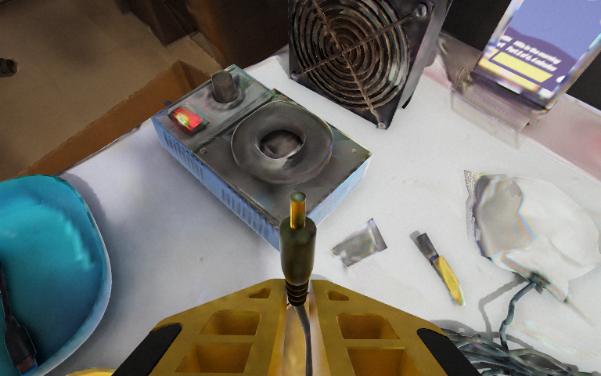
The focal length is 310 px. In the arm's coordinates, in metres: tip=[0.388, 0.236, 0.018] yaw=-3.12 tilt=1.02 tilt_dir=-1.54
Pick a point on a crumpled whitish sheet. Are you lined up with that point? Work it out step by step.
Crumpled whitish sheet: at (499, 213)
Where the gripper would land if lowered vertically: (297, 333)
Gap right in the picture: about 0.149 m
Gap up in the picture: about 0.082 m
Picture right, in the arm's axes = (cos(yaw), sin(yaw)) = (cos(-3.12), sin(-3.12)) = (-1.000, -0.022)
Picture up, in the arm's axes = (-sin(yaw), cos(yaw)) = (0.022, -1.000)
Move = gap right * picture right + gap up * picture up = 0.149 * (-1.000, -0.022) + 0.082 * (0.022, -1.000) = (-0.147, -0.085) m
New position = tip + move = (0.388, 0.236) + (-0.147, -0.085) = (0.241, 0.151) m
Distance to move = sqrt((-0.147)^2 + (-0.085)^2) = 0.170 m
Lined up (within 0.02 m)? 0.170 >= 0.02, so no
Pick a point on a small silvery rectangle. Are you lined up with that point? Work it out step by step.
Small silvery rectangle: at (354, 251)
Where the gripper would land if lowered vertically: (297, 333)
Gap right in the picture: about 0.041 m
Gap up in the picture: about 0.058 m
Picture right, in the arm's axes = (cos(yaw), sin(yaw)) = (cos(-3.12), sin(-3.12)) = (-1.000, -0.022)
Picture up, in the arm's axes = (-sin(yaw), cos(yaw)) = (0.022, -1.000)
Move = gap right * picture right + gap up * picture up = 0.041 * (-1.000, -0.022) + 0.058 * (0.022, -1.000) = (-0.040, -0.059) m
New position = tip + move = (0.388, 0.236) + (-0.040, -0.059) = (0.348, 0.177) m
Distance to move = sqrt((-0.040)^2 + (-0.059)^2) = 0.071 m
Lined up (within 0.02 m)? 0.071 >= 0.02, so no
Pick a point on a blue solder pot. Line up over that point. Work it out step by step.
Blue solder pot: at (245, 147)
Where the gripper would land if lowered vertically: (297, 333)
Gap right in the picture: about -0.038 m
Gap up in the picture: about 0.110 m
Picture right, in the arm's axes = (cos(yaw), sin(yaw)) = (cos(-3.12), sin(-3.12)) = (-1.000, -0.022)
Picture up, in the arm's axes = (-sin(yaw), cos(yaw)) = (0.022, -1.000)
Move = gap right * picture right + gap up * picture up = -0.038 * (-1.000, -0.022) + 0.110 * (0.022, -1.000) = (0.040, -0.109) m
New position = tip + move = (0.388, 0.236) + (0.040, -0.109) = (0.428, 0.127) m
Distance to move = sqrt(0.040^2 + (-0.109)^2) = 0.116 m
Lined up to begin with (within 0.02 m)? 0.116 >= 0.02, so no
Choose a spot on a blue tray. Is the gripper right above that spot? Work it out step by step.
Blue tray: at (35, 243)
Where the gripper would land if lowered vertically: (297, 333)
Gap right in the picture: about -0.198 m
Gap up in the picture: about 0.061 m
Picture right, in the arm's axes = (cos(yaw), sin(yaw)) = (cos(-3.12), sin(-3.12)) = (-1.000, -0.022)
Picture up, in the arm's axes = (-sin(yaw), cos(yaw)) = (0.022, -1.000)
Move = gap right * picture right + gap up * picture up = -0.198 * (-1.000, -0.022) + 0.061 * (0.022, -1.000) = (0.199, -0.057) m
New position = tip + move = (0.388, 0.236) + (0.199, -0.057) = (0.587, 0.179) m
Distance to move = sqrt(0.199^2 + (-0.057)^2) = 0.207 m
Lined up (within 0.02 m)? 0.207 >= 0.02, so no
